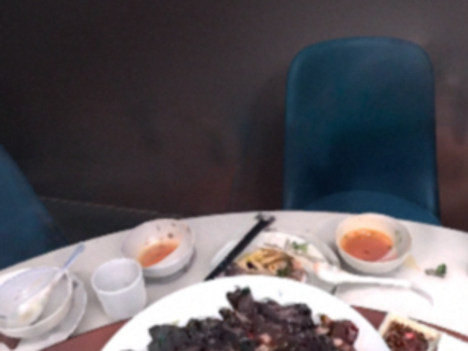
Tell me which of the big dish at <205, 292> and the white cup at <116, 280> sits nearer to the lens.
big dish
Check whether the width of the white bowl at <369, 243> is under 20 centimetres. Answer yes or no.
Yes
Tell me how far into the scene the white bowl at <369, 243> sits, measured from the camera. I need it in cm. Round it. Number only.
82
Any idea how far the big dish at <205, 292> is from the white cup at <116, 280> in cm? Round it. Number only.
19
